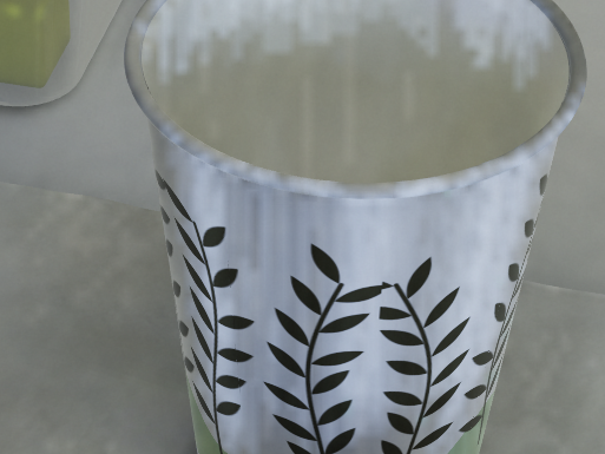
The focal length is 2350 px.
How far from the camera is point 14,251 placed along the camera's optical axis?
580mm

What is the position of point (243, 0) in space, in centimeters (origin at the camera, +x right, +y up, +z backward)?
(-1.2, 4.7, -48.2)

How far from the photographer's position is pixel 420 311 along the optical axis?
444mm

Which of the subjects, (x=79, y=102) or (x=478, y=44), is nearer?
(x=478, y=44)

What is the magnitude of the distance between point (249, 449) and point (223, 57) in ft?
0.266

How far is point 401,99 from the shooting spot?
1.641 feet

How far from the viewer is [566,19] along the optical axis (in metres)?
0.460

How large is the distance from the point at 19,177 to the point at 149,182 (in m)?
0.034

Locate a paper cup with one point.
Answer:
(365, 216)

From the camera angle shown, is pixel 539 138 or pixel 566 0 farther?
pixel 566 0

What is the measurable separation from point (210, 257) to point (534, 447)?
118 millimetres

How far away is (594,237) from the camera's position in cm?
59.4

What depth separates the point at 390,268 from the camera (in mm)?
433

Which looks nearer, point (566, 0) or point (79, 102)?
point (79, 102)

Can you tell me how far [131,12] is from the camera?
2.200 feet

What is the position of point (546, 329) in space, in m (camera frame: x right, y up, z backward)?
(0.058, -0.025, -0.562)

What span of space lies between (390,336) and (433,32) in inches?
2.97

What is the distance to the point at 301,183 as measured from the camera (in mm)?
416
